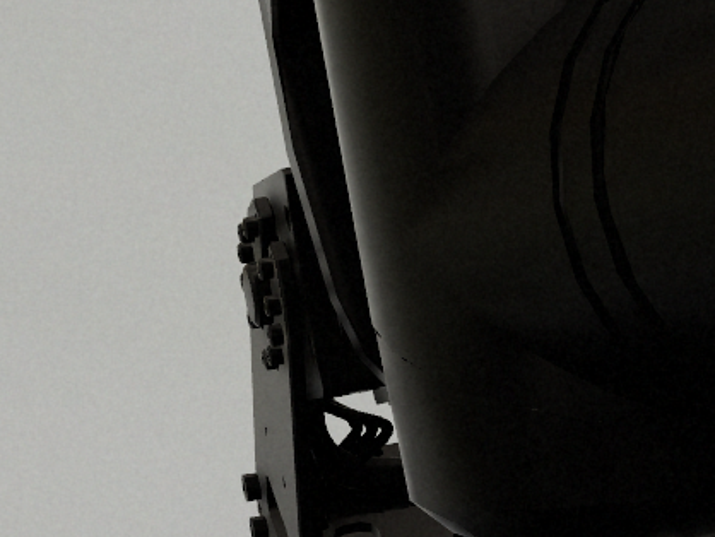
Point (5, 365) has a depth from the camera of 49.2 inches.
The segment joining point (606, 289) and point (437, 460) has a length of 2.1 inches.
The picture puts point (606, 289) at a depth of 26.8 inches.
